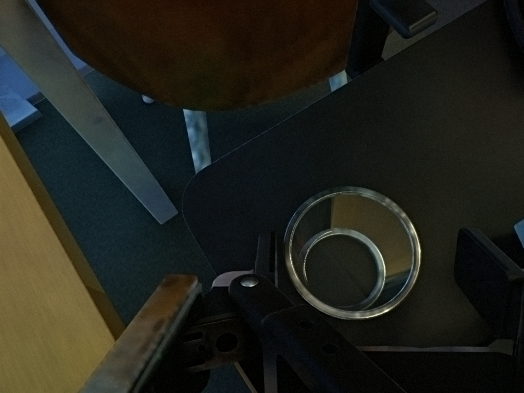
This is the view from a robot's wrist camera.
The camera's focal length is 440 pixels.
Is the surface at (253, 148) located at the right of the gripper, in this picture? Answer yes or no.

no

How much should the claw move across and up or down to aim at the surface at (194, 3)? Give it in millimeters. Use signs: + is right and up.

(-106, +110)

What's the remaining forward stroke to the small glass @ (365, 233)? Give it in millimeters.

19

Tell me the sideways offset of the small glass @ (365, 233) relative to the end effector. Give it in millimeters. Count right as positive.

+4

